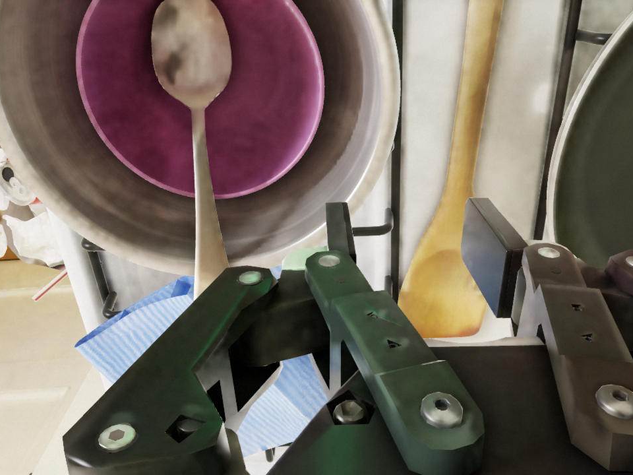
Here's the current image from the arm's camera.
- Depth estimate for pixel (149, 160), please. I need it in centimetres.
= 29.3
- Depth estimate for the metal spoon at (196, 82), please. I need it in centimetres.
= 28.9
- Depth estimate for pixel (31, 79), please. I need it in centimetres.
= 25.0
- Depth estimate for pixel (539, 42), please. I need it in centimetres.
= 33.0
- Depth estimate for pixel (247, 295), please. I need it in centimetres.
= 11.4
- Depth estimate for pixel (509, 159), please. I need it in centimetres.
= 36.5
